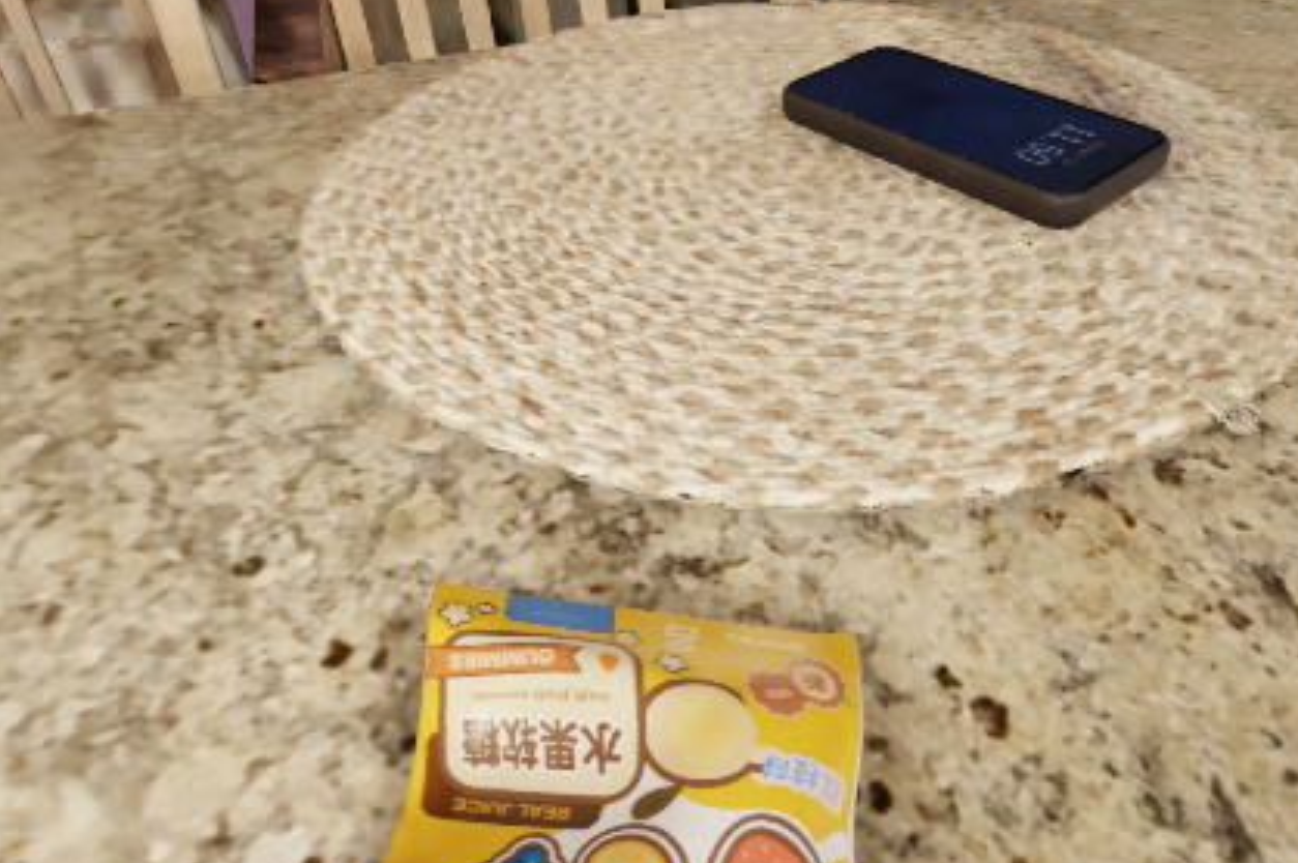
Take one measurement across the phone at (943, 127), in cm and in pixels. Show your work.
Physical span: about 14.6 cm
Edges: (795, 80), (1136, 189)
Span in pixels = sqrt((1136 - 795)^2 + (189 - 80)^2) = 358 px
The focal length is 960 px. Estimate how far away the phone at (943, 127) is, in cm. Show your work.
Distance = focal length * physical span / span in pixels = 960 * 14.6 / 358 = 39.2 cm
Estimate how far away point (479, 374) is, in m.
0.285
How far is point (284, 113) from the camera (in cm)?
45.3
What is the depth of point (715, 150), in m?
0.394
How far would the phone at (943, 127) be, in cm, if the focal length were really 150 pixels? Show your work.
Distance = focal length * physical span / span in pixels = 150 * 14.6 / 358 = 6.1 cm
